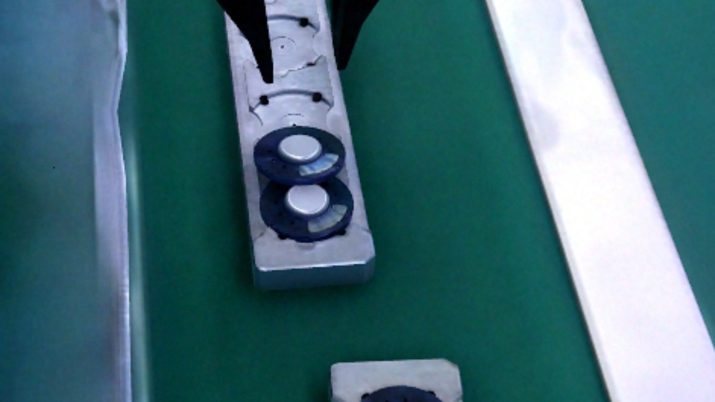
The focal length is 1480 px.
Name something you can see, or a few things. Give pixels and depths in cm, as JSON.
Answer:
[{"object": "filled tray", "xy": [430, 375], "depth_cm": 53.4}]

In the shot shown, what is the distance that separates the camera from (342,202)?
58.8cm

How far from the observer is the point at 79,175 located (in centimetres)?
61.1

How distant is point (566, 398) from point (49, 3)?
1.010 ft

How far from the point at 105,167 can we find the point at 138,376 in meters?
0.109

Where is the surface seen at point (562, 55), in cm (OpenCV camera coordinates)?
(9.3, -6.6, 67.4)

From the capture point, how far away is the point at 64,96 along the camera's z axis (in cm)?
64.3

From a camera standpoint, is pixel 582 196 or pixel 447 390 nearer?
pixel 447 390

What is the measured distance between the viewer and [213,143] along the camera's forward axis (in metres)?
0.629

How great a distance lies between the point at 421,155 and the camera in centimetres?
63.0

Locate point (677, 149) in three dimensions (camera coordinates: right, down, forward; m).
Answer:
(0.138, -0.022, 0.640)

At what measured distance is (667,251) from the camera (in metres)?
0.595

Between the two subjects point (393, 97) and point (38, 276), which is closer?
point (38, 276)

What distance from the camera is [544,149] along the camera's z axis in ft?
2.072

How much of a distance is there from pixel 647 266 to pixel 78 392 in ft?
0.744

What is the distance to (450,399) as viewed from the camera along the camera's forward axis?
527mm

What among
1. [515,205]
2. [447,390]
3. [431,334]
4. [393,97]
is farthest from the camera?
[393,97]

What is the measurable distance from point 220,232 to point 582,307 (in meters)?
0.146
